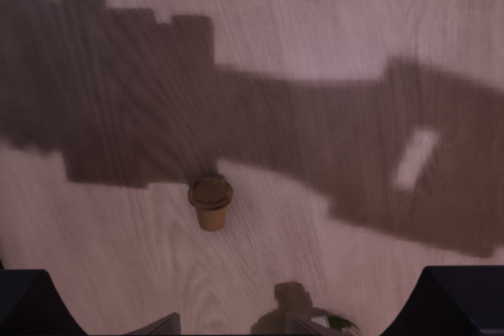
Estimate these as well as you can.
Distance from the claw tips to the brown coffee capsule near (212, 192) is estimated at 0.094 meters.
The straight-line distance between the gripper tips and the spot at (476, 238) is 0.214 meters.
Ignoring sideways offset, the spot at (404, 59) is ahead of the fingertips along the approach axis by 0.114 meters.
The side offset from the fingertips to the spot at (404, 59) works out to 0.107 meters right.
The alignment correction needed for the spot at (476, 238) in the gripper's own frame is 0.184 meters right and 0.038 meters down.
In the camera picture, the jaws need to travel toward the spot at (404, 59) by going up.
